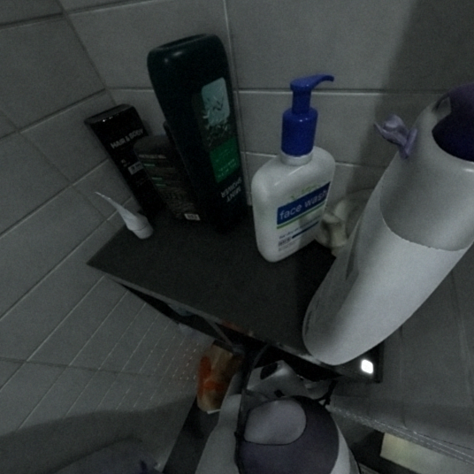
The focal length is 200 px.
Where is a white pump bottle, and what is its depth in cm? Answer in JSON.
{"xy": [292, 211], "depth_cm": 22.0}
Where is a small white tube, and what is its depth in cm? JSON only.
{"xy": [138, 221], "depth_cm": 31.6}
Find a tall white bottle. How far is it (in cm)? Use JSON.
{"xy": [401, 247], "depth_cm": 7.1}
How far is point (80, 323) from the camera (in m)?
0.351
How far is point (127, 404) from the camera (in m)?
0.524
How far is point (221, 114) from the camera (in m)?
0.210
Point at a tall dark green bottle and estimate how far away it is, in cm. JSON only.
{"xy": [184, 71], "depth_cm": 16.5}
